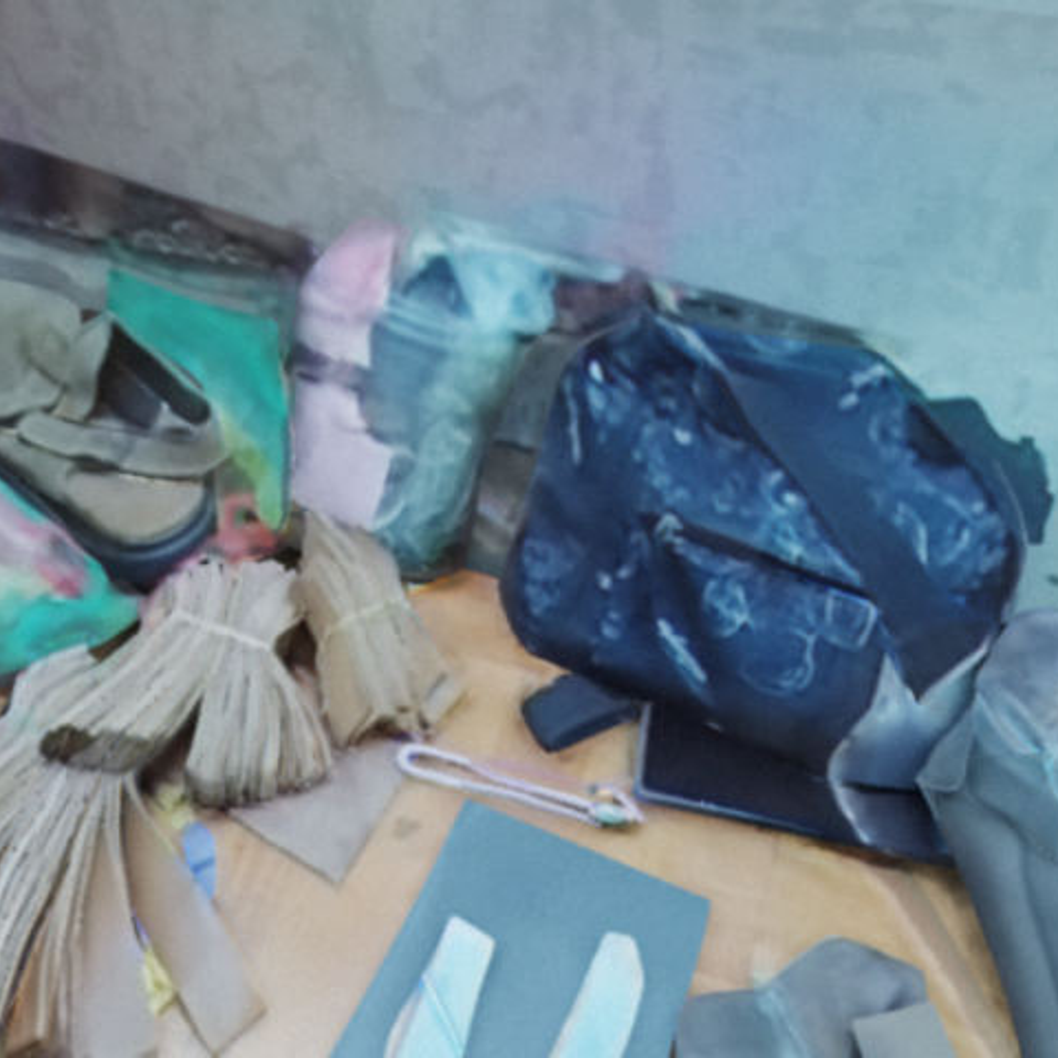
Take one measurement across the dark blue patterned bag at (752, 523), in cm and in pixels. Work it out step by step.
True size ≈ 27.4 cm
Edge pixels: (544, 435), (1002, 630)
Apparent size = √((1002 - 544)² + (630 - 435)²) = 498 px
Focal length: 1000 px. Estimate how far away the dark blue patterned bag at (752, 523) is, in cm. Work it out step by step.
Depth = focal length · true size / apparent size = 1000 · 27.4 / 498 = 55.0 cm
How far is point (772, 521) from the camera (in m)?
0.555
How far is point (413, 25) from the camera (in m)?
0.619
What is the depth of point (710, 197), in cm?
61.0
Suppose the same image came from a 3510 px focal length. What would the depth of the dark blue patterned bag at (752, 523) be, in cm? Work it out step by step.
Depth = focal length · true size / apparent size = 3510 · 27.4 / 498 = 193.1 cm
